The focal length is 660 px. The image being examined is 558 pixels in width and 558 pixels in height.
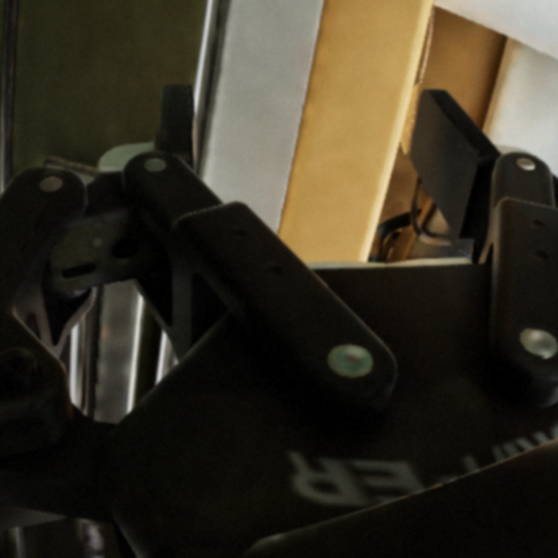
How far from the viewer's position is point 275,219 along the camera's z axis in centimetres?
26.1

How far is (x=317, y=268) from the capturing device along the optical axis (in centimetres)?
10.1

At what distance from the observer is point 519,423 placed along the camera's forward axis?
0.257 ft

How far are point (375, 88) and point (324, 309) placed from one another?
0.163 meters

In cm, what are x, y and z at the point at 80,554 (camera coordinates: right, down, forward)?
(-12.7, 18.8, 40.3)

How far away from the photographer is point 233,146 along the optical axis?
9.87 inches

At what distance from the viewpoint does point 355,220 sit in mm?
252

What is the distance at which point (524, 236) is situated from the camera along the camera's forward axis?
9.8 cm

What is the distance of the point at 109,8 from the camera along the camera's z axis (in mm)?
228

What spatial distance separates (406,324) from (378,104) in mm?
155

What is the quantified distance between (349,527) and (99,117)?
0.234m

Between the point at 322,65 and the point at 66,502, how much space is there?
0.617ft

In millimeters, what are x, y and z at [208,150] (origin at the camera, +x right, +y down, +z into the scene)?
(-28, -51, 254)

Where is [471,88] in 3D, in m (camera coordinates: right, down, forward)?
(0.121, -0.115, 0.385)

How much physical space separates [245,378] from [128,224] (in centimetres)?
4.5

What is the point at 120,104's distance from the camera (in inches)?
9.69

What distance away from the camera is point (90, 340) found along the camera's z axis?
0.321 meters
